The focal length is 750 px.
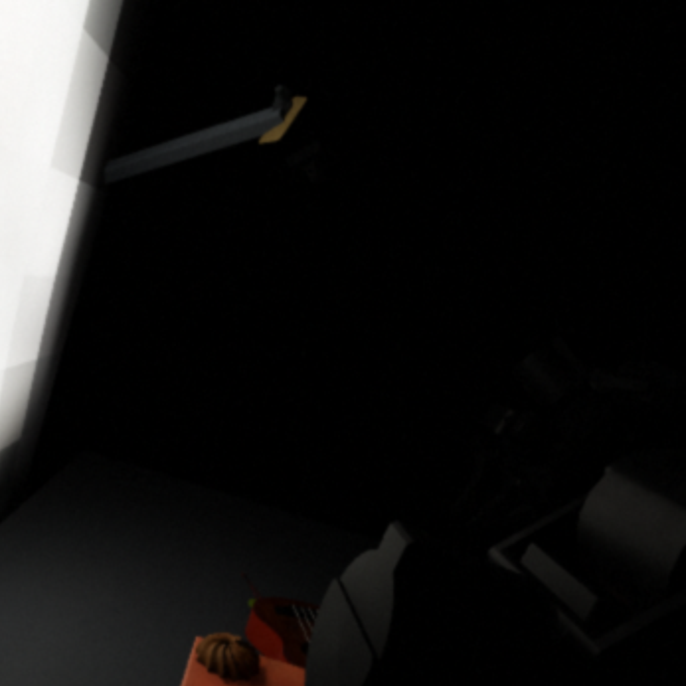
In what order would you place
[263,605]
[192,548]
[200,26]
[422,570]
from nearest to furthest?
[422,570]
[263,605]
[192,548]
[200,26]

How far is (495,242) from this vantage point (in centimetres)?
136.1

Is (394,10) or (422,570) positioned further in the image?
(394,10)

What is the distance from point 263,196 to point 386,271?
249 mm

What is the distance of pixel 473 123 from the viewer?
133.6 cm

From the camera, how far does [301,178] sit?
4.373 feet

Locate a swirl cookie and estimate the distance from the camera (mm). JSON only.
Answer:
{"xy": [218, 657], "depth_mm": 452}

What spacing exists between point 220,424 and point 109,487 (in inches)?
14.14

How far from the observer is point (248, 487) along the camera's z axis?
135.8 cm

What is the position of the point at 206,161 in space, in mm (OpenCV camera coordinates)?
(-240, -305, 1311)

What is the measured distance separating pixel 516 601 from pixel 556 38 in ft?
4.20

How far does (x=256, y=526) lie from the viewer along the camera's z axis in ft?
3.46

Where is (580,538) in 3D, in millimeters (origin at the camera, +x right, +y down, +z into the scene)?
(84, 71, 273)

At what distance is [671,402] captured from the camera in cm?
84.1

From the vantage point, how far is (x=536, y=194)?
4.451ft

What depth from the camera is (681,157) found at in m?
1.38

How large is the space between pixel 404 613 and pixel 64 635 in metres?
0.50

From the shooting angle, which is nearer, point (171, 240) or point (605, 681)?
point (605, 681)
